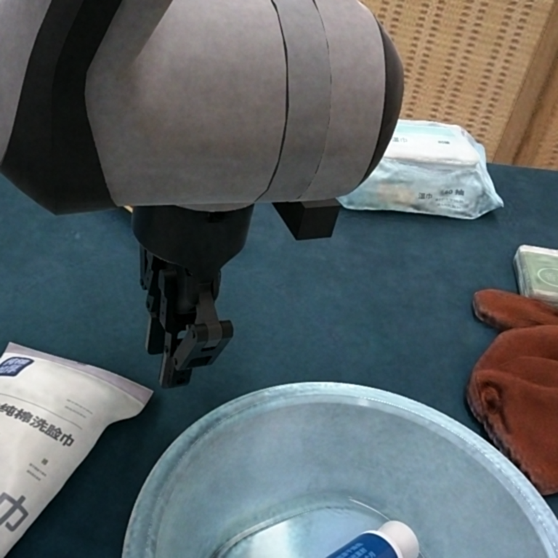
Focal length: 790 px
Is the surface at (x=508, y=544) at less than 0.34 meters from the camera? no
Is the surface at (x=329, y=359) at less than 0.4 meters from the camera? no
Is the surface at (x=80, y=173) at less than 0.1 meters from the camera? no
Is the surface at (x=350, y=245) at less than 0.3 meters from the camera? no
Is the surface at (x=57, y=255) at less than 0.4 meters from the camera? no
